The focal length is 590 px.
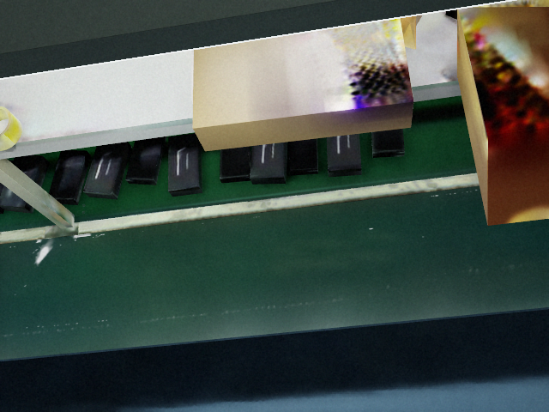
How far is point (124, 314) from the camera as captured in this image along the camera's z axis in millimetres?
1574

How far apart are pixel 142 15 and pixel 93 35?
0.159 ft

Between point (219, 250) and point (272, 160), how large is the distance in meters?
0.289

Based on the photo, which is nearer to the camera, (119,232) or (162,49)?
(162,49)

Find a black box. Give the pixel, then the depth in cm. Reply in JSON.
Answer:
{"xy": [105, 174], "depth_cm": 171.2}

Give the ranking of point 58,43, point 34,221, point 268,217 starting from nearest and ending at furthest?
1. point 58,43
2. point 268,217
3. point 34,221

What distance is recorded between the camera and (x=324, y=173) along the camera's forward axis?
1.651 meters

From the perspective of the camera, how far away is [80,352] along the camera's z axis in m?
1.556

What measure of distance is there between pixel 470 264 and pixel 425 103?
48.8 cm

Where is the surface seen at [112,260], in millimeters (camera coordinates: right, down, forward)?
(-447, 151, 1642)

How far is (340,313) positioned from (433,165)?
48.0 cm

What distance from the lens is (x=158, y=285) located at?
159.2 centimetres

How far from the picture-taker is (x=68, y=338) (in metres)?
1.572

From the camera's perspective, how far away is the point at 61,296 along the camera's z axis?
1.623 metres

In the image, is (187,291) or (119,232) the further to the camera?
(119,232)

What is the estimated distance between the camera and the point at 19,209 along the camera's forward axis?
1.726 metres

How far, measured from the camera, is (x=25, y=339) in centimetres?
159.0

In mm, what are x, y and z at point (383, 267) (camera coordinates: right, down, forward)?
(277, 157, 1517)
